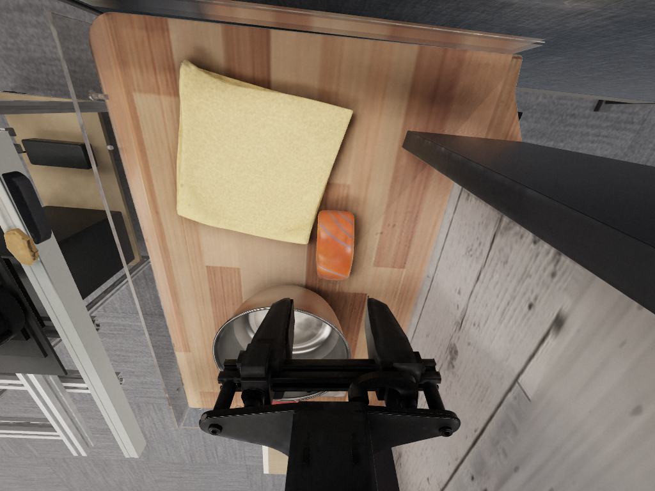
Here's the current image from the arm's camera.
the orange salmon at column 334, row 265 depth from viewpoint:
20.3 centimetres
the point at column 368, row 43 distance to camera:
15.9 centimetres
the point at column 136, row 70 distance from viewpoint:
16.4 centimetres
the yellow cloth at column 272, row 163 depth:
18.4 centimetres
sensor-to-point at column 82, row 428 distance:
38.6 centimetres
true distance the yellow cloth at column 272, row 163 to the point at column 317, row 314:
11.7 centimetres
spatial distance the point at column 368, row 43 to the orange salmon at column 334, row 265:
14.6 centimetres
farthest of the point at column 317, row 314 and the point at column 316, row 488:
the point at column 317, row 314
